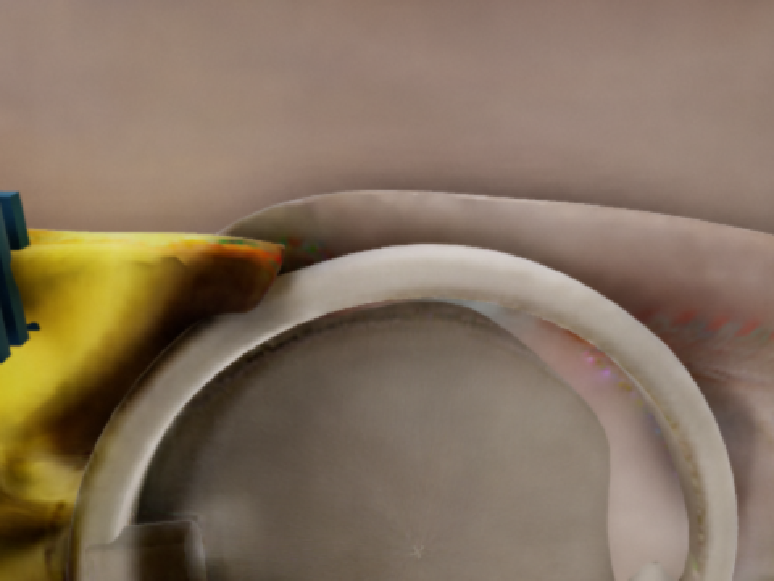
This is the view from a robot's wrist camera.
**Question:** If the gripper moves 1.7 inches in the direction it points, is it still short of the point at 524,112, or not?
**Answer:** No

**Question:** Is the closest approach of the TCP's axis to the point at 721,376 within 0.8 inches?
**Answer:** No

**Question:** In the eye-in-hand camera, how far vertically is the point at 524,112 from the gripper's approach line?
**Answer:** 0.5 inches up

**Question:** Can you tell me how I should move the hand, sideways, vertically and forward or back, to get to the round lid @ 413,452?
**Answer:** 0.1 inches left, 1.3 inches down and 0.4 inches forward

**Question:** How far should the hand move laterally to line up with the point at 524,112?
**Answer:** 0.5 inches right

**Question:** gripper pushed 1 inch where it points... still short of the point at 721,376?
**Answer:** No

